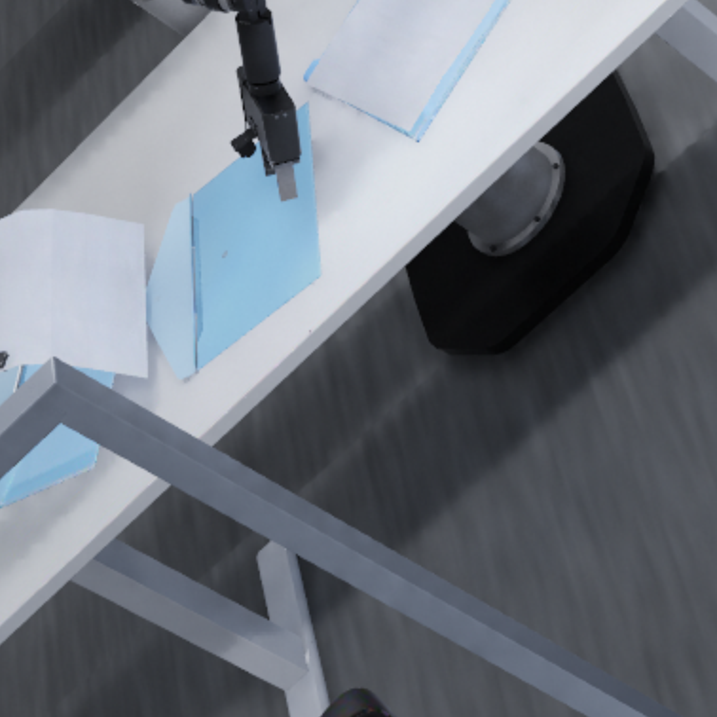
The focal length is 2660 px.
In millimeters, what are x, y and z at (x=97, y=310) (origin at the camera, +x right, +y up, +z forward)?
(-353, 66, 3618)

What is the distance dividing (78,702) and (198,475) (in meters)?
2.932

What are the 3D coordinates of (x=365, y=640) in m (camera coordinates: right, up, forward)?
(0.011, -0.451, 4.289)

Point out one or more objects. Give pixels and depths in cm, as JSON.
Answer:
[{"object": "light blue document pouch", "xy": [266, 255], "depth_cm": 353.9}, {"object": "blank paper sheet", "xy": [86, 291], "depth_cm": 363.6}]

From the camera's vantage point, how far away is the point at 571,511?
4056 millimetres

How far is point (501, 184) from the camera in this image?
433.3 centimetres

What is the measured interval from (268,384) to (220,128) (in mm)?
531

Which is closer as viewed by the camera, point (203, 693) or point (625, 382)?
point (625, 382)

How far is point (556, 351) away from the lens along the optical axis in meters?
4.263

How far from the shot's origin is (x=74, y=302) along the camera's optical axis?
142.35 inches

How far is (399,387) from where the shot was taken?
453.9cm

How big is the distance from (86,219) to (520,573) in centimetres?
88.7

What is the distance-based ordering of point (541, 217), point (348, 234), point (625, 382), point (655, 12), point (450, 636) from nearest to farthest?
point (450, 636)
point (655, 12)
point (348, 234)
point (625, 382)
point (541, 217)

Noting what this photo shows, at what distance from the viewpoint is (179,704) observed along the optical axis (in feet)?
15.057

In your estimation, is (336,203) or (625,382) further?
(625,382)

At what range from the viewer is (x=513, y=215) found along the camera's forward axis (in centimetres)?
436.9

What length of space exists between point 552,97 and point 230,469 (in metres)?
1.340

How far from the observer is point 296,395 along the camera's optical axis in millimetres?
4761
